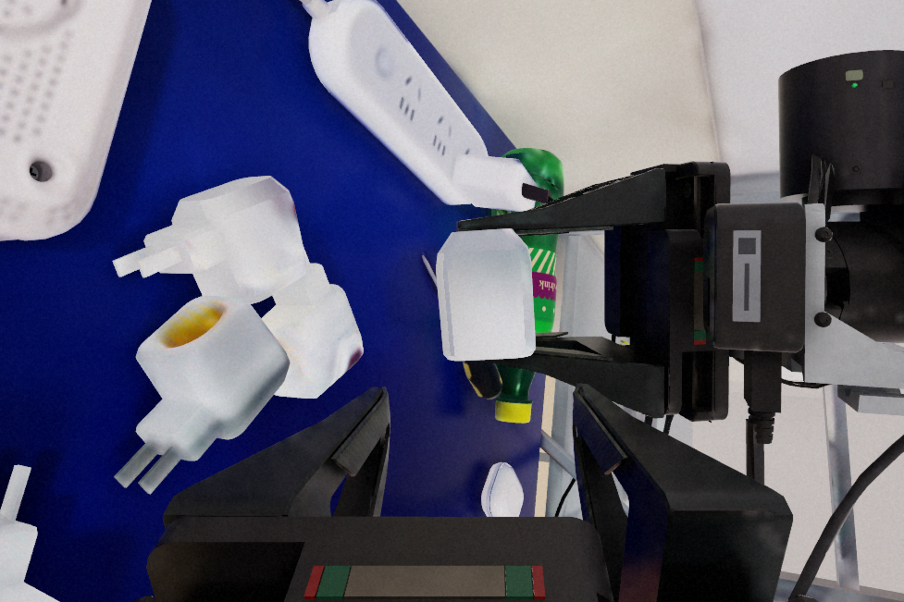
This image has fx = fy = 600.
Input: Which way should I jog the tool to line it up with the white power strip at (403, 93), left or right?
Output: Left
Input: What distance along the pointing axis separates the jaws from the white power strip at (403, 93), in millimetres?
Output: 226 mm
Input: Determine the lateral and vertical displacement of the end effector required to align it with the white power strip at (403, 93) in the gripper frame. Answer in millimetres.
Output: Left by 50 mm / up by 65 mm
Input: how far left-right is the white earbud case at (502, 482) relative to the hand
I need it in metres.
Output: Right by 0.013 m
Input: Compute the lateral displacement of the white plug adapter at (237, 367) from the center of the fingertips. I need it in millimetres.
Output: Left by 100 mm
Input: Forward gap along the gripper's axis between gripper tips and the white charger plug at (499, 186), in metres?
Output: 0.245 m
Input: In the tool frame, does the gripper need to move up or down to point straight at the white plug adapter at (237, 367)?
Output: Down
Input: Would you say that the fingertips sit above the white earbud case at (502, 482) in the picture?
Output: Yes
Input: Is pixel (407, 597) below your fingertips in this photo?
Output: Yes
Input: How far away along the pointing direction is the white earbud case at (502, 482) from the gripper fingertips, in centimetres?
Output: 25.9 cm
